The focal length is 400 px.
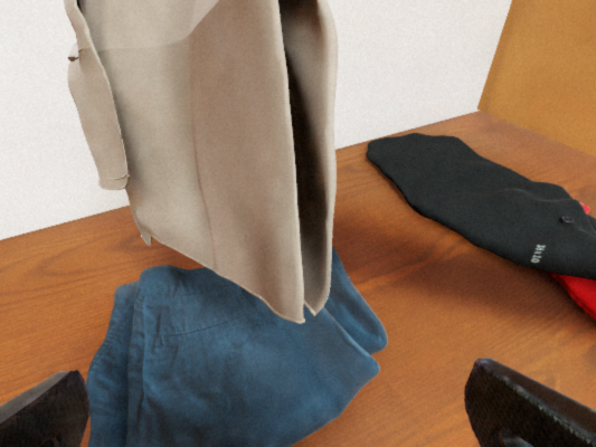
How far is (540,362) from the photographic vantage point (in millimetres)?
446

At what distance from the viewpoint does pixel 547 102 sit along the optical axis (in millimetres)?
874

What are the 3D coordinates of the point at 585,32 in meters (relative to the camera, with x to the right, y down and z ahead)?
(0.540, -0.360, 0.780)

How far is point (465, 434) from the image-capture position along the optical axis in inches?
15.01

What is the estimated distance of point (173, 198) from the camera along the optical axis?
0.866ft

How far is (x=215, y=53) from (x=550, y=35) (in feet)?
2.983

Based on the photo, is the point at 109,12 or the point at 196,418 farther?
the point at 196,418

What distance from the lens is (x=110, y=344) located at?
1.212 ft

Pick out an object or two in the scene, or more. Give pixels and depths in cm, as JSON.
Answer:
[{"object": "khaki trousers", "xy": [210, 125], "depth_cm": 19.9}, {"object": "black cloth", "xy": [533, 227], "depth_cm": 58.1}]

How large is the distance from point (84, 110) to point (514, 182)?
67.8cm

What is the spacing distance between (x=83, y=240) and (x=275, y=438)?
42.1 centimetres

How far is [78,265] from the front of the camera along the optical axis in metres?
0.538

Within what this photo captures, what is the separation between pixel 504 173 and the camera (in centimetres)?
71.6

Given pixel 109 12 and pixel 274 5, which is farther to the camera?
pixel 109 12

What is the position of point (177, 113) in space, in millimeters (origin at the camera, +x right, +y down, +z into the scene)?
(-74, -67, 238)

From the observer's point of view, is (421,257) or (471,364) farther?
(421,257)

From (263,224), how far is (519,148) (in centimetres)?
85.0

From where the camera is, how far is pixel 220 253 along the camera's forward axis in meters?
0.226
